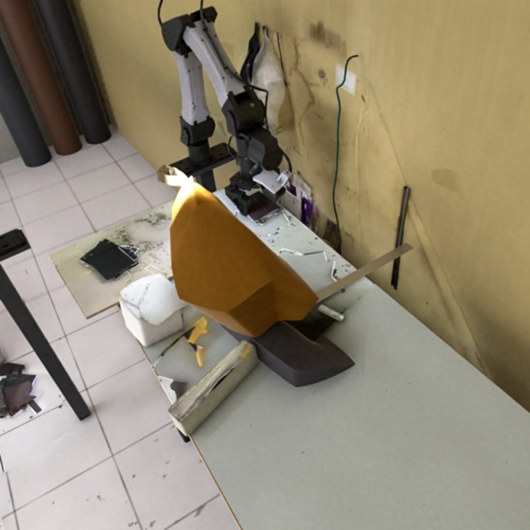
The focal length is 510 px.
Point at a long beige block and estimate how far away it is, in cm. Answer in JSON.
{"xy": [186, 420], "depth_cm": 84.5}
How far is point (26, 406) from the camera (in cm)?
180.8
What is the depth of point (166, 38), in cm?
118.8
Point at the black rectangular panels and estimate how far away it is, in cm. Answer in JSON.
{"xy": [109, 261], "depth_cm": 118.4}
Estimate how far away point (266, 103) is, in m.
1.262
